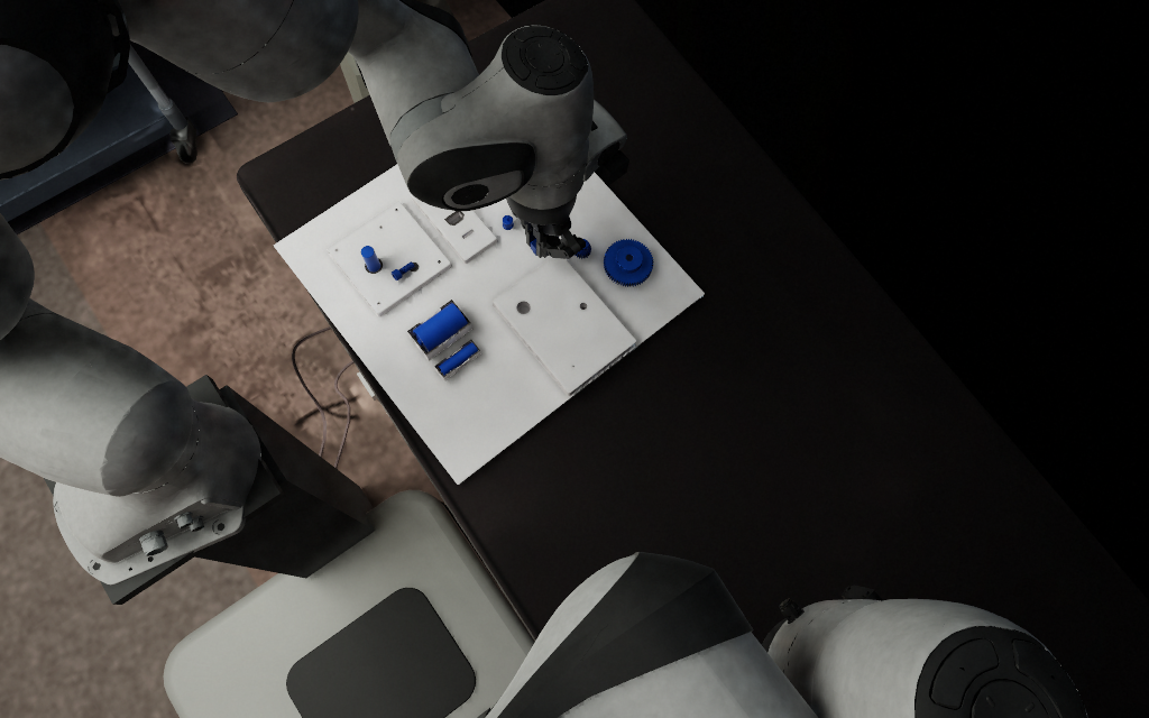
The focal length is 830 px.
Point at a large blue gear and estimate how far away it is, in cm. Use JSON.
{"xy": [630, 257], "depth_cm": 103.2}
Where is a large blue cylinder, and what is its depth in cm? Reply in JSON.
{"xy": [441, 327], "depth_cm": 97.1}
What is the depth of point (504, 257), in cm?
103.7
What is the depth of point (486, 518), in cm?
94.4
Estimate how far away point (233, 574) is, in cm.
164.9
